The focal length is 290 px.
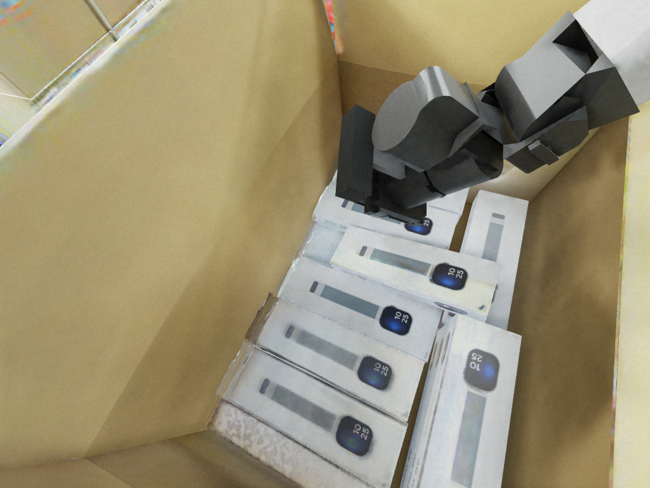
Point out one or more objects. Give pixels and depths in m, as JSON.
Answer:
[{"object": "white watch box", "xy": [312, 335], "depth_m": 0.422}]

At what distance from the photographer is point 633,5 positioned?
17.3 centimetres

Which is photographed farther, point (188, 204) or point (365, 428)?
point (365, 428)

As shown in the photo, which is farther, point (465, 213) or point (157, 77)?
point (465, 213)

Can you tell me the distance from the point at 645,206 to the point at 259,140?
0.373 meters

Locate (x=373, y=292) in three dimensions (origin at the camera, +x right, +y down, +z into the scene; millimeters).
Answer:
(74, 74, 440)

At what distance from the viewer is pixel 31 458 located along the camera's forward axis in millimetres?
198

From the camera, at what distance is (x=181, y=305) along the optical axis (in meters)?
0.291

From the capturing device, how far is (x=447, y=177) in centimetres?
27.5

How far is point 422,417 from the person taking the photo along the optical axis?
1.265 ft

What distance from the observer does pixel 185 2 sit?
0.234 m

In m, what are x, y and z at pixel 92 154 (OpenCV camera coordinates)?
(-0.154, -0.060, 0.193)

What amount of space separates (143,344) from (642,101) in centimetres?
42.2

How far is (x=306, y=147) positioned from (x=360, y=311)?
0.255 metres

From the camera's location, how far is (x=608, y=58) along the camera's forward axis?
0.177 metres

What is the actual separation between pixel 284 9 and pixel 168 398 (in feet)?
1.449

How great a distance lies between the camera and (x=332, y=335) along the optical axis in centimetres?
41.9

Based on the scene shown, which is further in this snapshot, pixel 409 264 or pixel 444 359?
pixel 409 264
